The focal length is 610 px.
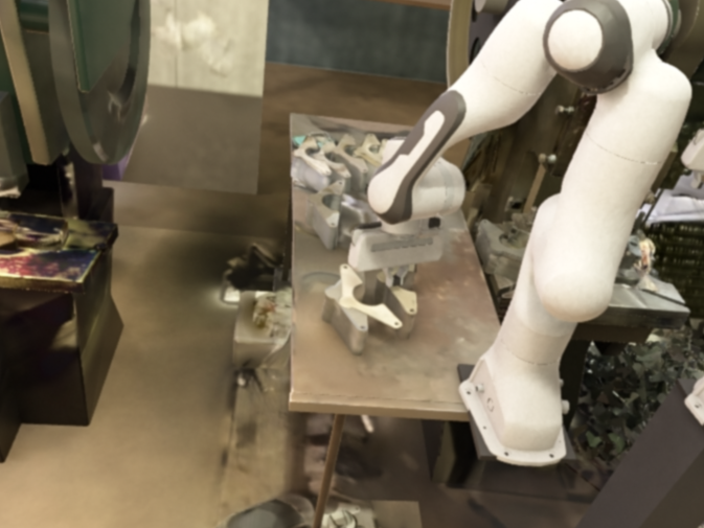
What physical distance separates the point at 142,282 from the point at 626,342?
1.75 m

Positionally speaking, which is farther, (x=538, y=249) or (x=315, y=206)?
(x=315, y=206)

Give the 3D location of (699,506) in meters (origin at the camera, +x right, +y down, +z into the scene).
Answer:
(0.741, 0.517, 1.314)

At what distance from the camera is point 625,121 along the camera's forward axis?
76.7 cm

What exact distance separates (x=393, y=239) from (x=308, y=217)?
0.37 metres

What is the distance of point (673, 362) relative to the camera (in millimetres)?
2202

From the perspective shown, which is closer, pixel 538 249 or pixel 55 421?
pixel 538 249

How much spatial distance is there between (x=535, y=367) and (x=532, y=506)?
1.07 m

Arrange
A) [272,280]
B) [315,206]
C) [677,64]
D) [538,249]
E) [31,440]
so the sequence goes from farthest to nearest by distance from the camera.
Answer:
[272,280] > [31,440] > [315,206] > [677,64] > [538,249]

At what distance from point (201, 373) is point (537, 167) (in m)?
1.29

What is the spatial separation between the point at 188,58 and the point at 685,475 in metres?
2.39

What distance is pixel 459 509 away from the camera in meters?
1.86

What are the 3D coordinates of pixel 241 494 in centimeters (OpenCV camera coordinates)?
(-32.2, 66.8, 179.8)

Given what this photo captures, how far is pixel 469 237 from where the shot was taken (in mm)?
1553

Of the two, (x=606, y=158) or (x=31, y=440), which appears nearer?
(x=606, y=158)

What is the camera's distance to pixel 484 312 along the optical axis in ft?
4.39

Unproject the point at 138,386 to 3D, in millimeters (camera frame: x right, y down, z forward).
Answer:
(-705, 404, 2042)

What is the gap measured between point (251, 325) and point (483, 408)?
3.885 ft

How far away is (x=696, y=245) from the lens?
2469 millimetres

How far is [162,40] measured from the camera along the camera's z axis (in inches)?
103.34

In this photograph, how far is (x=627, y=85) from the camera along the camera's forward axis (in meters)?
0.75

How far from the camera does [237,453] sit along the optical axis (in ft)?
6.23

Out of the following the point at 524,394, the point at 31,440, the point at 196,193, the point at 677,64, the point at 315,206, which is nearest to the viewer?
the point at 524,394
